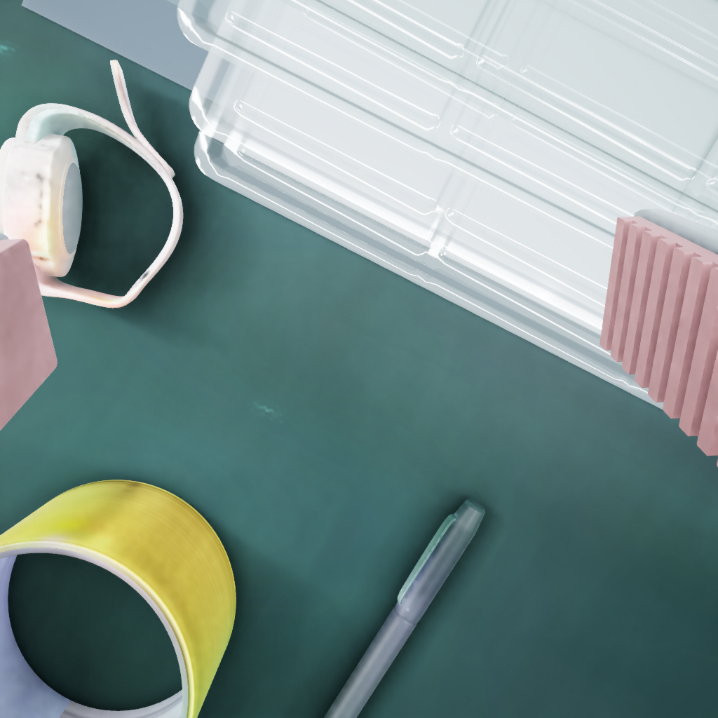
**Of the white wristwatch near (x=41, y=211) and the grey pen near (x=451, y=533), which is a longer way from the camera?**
The grey pen

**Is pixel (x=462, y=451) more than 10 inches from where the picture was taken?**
Nope

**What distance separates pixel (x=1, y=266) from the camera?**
Approx. 3.2 inches

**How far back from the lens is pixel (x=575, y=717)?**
Approx. 9.1 inches

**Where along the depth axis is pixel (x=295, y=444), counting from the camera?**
Approx. 8.7 inches

